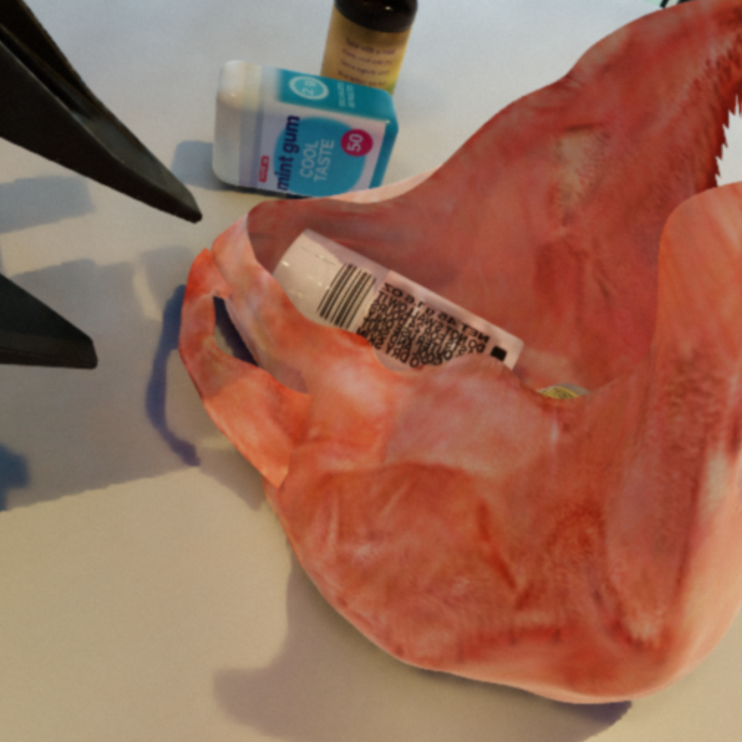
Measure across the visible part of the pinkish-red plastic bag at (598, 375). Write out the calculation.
Physical span ≈ 20.9 cm
Opposite edges: (477, 128), (724, 633)
Span in pixels = √((724 - 477)² + (633 - 128)²) = 562 px
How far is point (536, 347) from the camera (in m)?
0.37
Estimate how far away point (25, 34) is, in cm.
18.9
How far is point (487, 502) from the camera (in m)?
0.21
